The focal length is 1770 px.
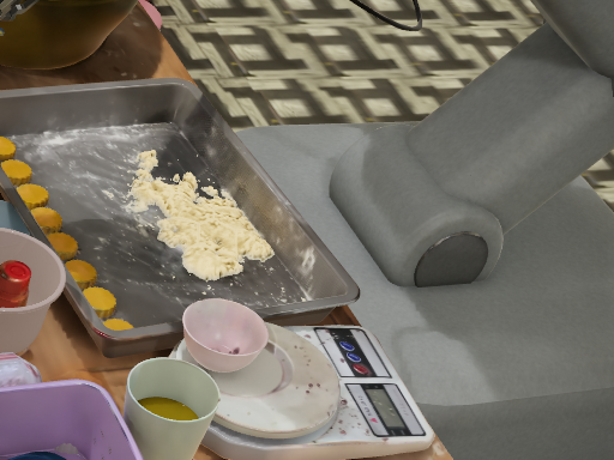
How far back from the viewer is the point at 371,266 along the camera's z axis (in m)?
2.125

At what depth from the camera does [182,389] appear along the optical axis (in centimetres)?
163.3

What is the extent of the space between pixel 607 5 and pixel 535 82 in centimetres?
17.2

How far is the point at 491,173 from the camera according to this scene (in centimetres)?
209.2

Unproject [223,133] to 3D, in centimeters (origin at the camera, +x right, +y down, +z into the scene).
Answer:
(-9.6, -11.1, 203.5)

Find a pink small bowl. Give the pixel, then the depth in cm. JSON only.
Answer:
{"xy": [221, 336], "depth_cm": 173.5}

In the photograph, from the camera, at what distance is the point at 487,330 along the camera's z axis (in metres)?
2.082

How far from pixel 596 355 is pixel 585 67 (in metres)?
0.342

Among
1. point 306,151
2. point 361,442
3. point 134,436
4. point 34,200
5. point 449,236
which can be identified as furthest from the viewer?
point 306,151

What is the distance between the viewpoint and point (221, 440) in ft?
5.423

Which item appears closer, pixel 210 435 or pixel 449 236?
pixel 210 435

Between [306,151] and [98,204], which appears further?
[306,151]

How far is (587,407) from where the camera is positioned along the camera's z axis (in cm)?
208.9

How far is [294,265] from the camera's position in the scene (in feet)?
6.310

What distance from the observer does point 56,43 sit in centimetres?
207.8

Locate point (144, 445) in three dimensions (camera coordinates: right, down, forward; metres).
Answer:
(-0.145, 0.192, 1.579)

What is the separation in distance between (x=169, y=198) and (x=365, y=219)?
28.4 centimetres

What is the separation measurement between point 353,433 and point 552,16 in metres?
0.571
